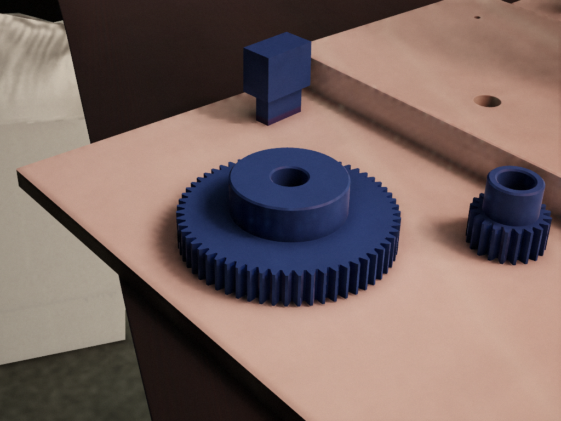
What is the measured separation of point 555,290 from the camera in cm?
24.2

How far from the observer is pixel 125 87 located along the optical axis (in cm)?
35.6

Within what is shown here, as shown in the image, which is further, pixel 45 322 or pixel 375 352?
pixel 45 322

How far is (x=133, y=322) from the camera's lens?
0.238 metres

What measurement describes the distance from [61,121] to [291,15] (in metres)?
0.981

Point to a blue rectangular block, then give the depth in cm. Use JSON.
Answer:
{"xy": [280, 77], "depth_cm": 30.9}

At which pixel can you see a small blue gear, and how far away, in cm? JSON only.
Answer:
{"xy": [505, 226], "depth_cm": 24.8}

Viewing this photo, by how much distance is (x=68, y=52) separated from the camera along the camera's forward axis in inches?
51.90

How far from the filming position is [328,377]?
0.213 metres

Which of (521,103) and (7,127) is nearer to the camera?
(521,103)

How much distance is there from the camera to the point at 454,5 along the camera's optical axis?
38.4cm

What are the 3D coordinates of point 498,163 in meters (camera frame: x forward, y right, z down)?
(0.282, 0.067, -0.015)

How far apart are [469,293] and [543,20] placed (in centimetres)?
17.3

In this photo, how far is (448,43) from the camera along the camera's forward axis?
34.8 cm

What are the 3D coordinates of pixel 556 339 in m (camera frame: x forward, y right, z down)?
(0.226, 0.068, 0.032)

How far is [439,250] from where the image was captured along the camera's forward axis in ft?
0.843

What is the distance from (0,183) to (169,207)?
114.9 centimetres

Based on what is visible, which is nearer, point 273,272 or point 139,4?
point 273,272

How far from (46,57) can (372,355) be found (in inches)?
46.27
